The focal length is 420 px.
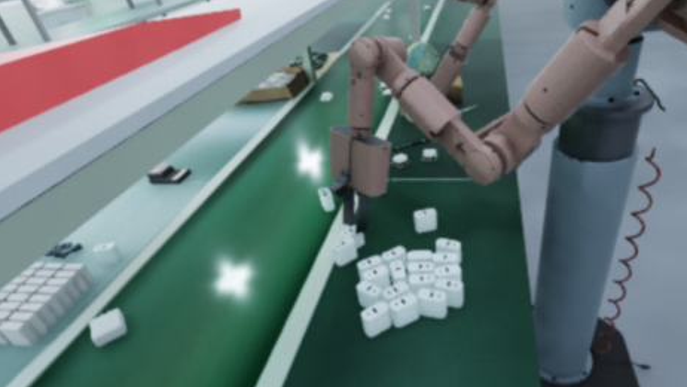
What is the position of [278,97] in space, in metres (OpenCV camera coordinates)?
(-0.258, -0.392, 1.778)

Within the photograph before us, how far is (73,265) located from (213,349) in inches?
16.48

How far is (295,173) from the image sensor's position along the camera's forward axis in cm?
121.9

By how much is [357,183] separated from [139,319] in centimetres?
48.8

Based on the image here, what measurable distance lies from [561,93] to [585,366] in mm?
1090

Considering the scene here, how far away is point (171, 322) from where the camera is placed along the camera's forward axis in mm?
799

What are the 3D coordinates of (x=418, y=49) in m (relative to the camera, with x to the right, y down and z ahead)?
(0.233, -0.437, 1.295)

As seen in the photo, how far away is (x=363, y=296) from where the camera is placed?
2.361ft

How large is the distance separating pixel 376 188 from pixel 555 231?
527 mm

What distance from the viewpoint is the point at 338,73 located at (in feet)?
6.522

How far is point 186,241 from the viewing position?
101.9cm

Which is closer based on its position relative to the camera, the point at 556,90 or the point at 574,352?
the point at 556,90

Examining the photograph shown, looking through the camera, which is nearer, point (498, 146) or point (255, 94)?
point (498, 146)

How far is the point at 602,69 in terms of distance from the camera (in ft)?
1.628

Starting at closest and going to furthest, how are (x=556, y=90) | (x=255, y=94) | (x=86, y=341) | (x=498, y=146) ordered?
(x=556, y=90)
(x=498, y=146)
(x=86, y=341)
(x=255, y=94)

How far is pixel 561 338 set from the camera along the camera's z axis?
114.7 cm

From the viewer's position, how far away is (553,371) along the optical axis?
123.2 cm
